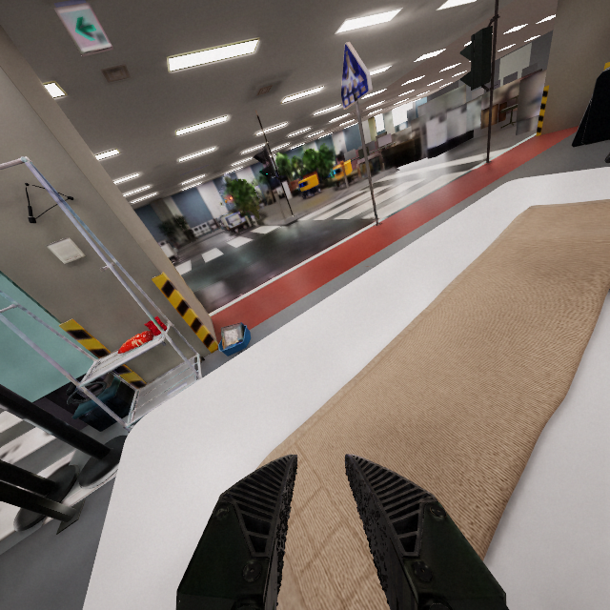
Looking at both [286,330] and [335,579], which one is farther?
[286,330]

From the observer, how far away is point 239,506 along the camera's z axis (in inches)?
3.50

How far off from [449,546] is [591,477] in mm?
185

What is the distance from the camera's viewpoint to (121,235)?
1.449 metres

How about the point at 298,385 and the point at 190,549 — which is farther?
the point at 298,385

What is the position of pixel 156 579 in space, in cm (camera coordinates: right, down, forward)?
(-13.2, 24.4, 19.2)

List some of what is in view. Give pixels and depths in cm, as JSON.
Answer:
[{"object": "post", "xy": [106, 457], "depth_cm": 135.1}, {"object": "rack", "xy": [157, 396], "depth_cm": 160.2}]

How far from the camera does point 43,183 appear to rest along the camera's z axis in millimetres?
1071

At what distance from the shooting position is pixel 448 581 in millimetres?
62

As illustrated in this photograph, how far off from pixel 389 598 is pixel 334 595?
0.390 ft

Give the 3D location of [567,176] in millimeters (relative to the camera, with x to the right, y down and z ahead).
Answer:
(695, -339, 572)

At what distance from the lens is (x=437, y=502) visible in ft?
0.291

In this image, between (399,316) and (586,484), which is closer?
(586,484)

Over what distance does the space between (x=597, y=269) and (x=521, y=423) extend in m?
0.278

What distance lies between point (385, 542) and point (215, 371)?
1.263 feet

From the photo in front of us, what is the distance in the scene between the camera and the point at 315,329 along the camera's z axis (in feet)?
1.341

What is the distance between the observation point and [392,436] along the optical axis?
0.708 feet

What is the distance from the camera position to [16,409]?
109.2cm
